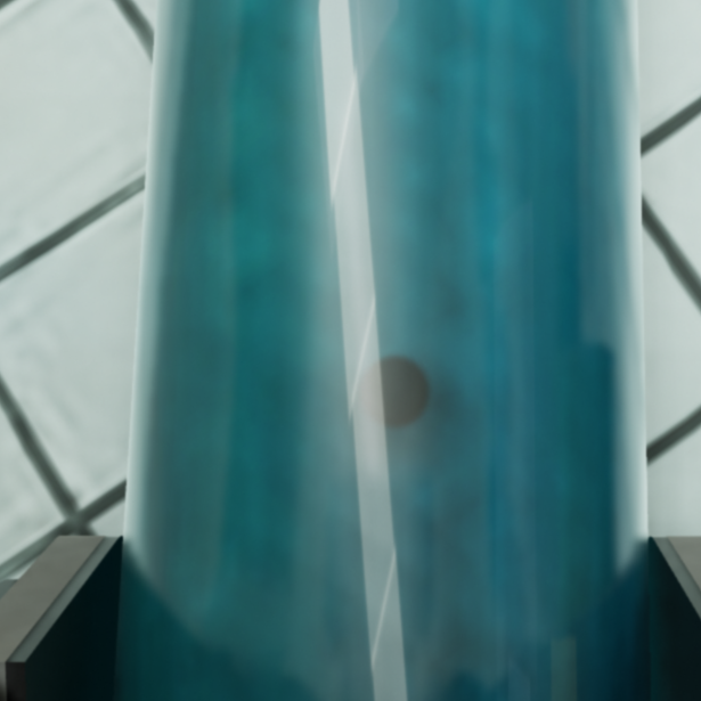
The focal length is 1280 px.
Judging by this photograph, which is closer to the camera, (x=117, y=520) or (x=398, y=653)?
(x=398, y=653)

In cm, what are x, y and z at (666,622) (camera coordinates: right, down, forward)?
(3.2, 2.7, 12.8)

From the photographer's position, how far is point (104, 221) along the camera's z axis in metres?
0.193

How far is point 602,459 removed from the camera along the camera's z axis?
4.62 inches

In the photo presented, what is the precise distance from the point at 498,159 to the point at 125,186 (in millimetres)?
92

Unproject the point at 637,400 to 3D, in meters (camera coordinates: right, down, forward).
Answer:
(0.029, 0.005, 0.127)

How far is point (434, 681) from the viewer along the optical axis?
4.16 inches

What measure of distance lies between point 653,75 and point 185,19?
9.0cm

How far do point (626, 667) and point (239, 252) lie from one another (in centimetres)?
5.2

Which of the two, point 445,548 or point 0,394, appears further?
point 0,394

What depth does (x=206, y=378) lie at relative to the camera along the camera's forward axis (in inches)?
4.55

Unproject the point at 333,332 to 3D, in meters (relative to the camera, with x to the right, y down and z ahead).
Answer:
(-0.001, -0.002, 0.111)

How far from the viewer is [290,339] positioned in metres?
0.112

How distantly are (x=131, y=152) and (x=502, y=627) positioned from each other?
0.112 m

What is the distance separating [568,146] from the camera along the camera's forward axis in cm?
12.0

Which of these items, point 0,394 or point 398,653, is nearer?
point 398,653

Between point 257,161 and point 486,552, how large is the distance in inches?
1.59

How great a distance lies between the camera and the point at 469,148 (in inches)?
4.51

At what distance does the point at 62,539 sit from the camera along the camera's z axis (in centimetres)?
13.8

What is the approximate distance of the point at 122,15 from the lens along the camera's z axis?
19.9cm

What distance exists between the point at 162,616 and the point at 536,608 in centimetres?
3.3
